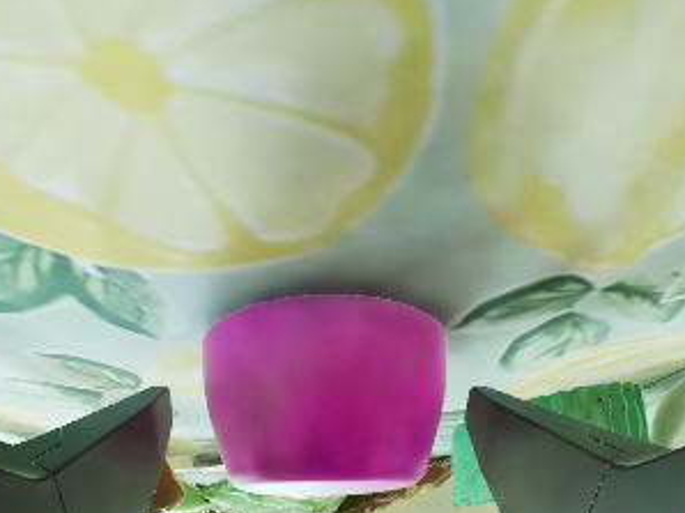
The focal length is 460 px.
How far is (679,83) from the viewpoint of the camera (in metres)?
0.05

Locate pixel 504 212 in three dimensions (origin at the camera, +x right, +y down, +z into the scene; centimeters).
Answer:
(2.6, -0.7, 7.1)

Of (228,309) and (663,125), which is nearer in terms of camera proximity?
(663,125)

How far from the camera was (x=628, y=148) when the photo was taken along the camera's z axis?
5.8cm

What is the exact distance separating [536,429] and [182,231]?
73 millimetres

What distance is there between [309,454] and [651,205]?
0.246ft

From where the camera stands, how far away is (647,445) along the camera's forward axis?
6.4 cm

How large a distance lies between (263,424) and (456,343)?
0.189 ft

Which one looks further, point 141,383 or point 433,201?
point 141,383

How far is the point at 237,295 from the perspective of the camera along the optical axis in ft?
0.29

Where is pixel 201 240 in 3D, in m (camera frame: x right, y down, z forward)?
(-0.023, -0.003, 0.072)

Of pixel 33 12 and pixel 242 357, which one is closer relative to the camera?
pixel 33 12

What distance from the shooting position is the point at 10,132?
4.8 centimetres

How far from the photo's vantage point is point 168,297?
87 mm

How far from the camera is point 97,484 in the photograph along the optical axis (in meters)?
0.06

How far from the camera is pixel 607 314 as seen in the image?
104mm

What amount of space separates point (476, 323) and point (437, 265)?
3.0cm
